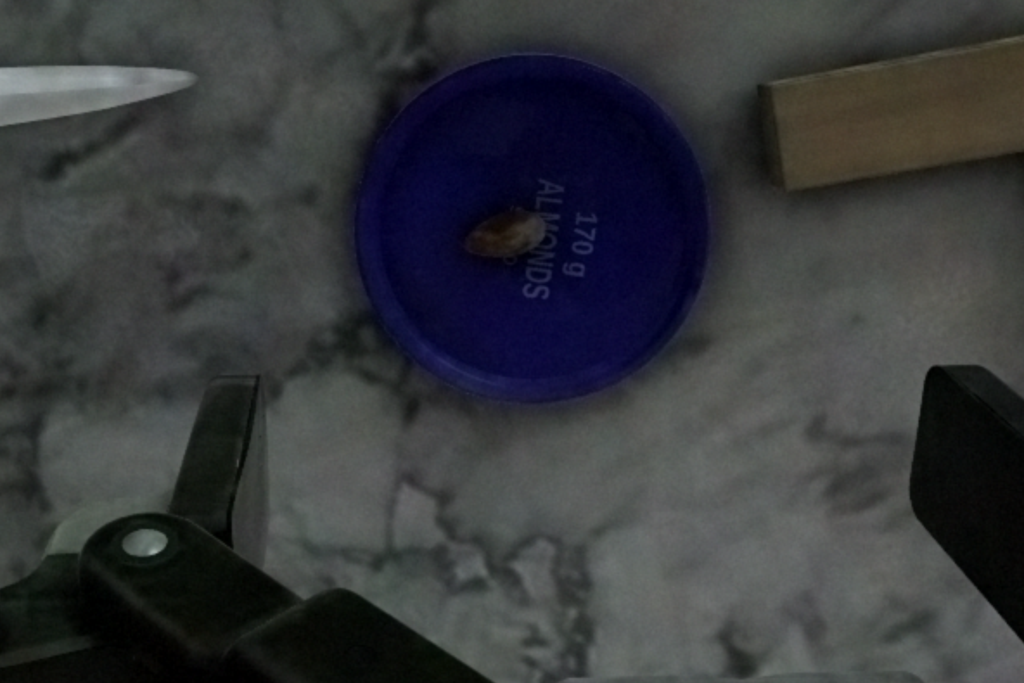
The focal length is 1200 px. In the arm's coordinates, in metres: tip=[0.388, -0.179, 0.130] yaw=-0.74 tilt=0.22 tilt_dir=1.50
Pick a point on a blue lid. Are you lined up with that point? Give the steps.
Blue lid: at (559, 165)
Spot straight below the gripper: (544, 247)
Error right in the picture ≈ 0.003 m
Error up in the picture ≈ 0.020 m
Picture right, in the arm's axes = (cos(yaw), sin(yaw)) = (cos(-0.74), sin(-0.74)) = (0.738, -0.674)
Picture up, in the arm's axes = (-sin(yaw), cos(yaw)) = (0.674, 0.738)
Move = error right × picture right + error up × picture up = 0.003 × (0.738, -0.674) + 0.020 × (0.674, 0.738) = (0.016, 0.013) m
New position = tip + move = (0.388, -0.179) + (0.016, 0.013) = (0.404, -0.166) m
Length of the move = √(0.016² + 0.013²) = 0.021 m
Lined up (within 0.02 m)? 0.021 ≥ 0.02, so no
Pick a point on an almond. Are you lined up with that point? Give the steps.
Almond: at (507, 234)
Spot straight below the gripper: (544, 247)
Error right in the picture ≈ -0.010 m
Error up in the picture ≈ 0.005 m
Picture right, in the arm's axes = (cos(yaw), sin(yaw)) = (cos(-0.74), sin(-0.74)) = (0.738, -0.674)
Picture up, in the arm's axes = (-sin(yaw), cos(yaw)) = (0.674, 0.738)
Move = error right × picture right + error up × picture up = -0.010 × (0.738, -0.674) + 0.005 × (0.674, 0.738) = (-0.004, 0.010) m
New position = tip + move = (0.388, -0.179) + (-0.004, 0.010) = (0.384, -0.169) m
Length of the move = √((-0.004)² + 0.010²) = 0.011 m
Lined up (within 0.02 m)? 0.011 < 0.02, so yes
